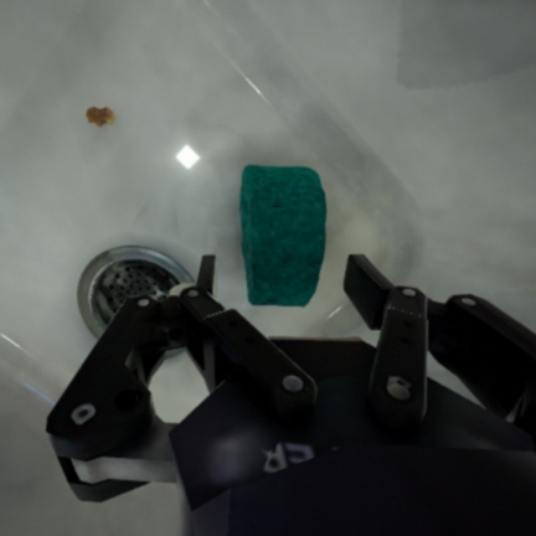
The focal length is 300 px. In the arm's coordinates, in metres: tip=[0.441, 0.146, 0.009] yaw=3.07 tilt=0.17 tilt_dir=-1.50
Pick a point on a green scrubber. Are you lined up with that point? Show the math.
Green scrubber: pixel (293, 201)
Going straight down, the gripper lands at: (263, 236)
Offset right in the image ≈ 0.007 m
Offset up in the image ≈ 0.035 m
Image right, in the arm's axes = (cos(yaw), sin(yaw)) = (cos(3.07), sin(3.07)) = (-0.997, 0.072)
Image up, in the arm's axes = (-sin(yaw), cos(yaw)) = (-0.072, -0.997)
Move = offset right × image right + offset up × image up = 0.007 × (-0.997, 0.072) + 0.035 × (-0.072, -0.997) = (-0.009, -0.034) m
Goal = tip + move = (0.441, 0.146) + (-0.009, -0.034) = (0.432, 0.112) m
Length of the move = √((-0.009)² + (-0.034)²) = 0.035 m
Lined up (within 0.02 m)? 0.035 ≥ 0.02, so no
